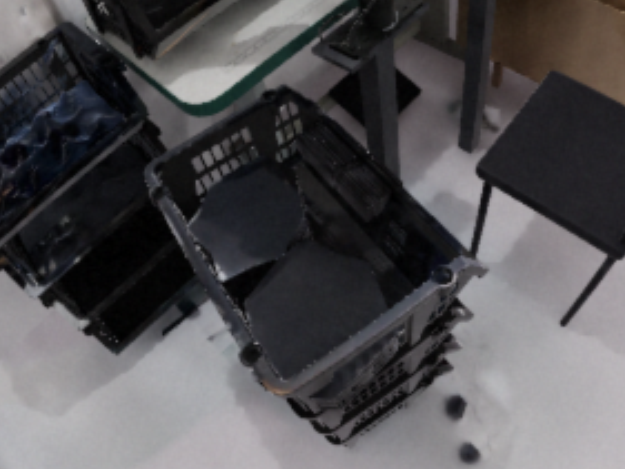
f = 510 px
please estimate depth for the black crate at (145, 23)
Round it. 30 in
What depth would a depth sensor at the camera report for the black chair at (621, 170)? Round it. 37 in
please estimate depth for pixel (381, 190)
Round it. 32 in
